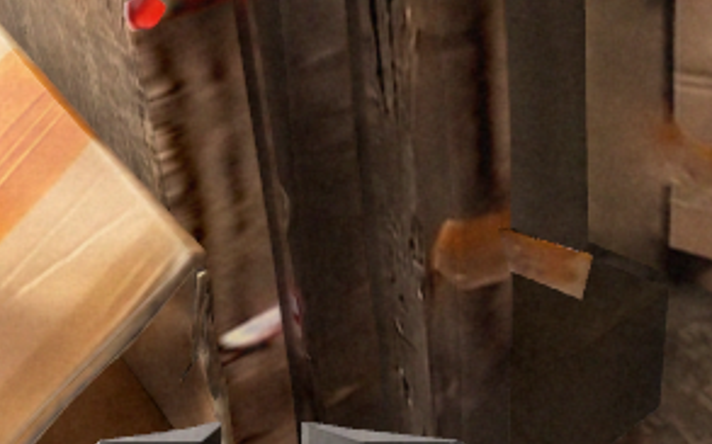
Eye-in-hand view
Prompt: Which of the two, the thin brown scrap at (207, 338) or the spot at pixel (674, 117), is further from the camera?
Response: The spot at pixel (674, 117) is the farther one.

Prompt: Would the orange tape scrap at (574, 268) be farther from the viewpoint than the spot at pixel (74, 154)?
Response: Yes

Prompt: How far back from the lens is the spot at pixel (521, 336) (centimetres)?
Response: About 43.8 centimetres.

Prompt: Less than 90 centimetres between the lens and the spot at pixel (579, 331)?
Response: Yes

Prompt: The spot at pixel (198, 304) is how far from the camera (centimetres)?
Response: Estimated at 21.2 centimetres.

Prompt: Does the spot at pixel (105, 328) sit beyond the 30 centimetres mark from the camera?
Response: No

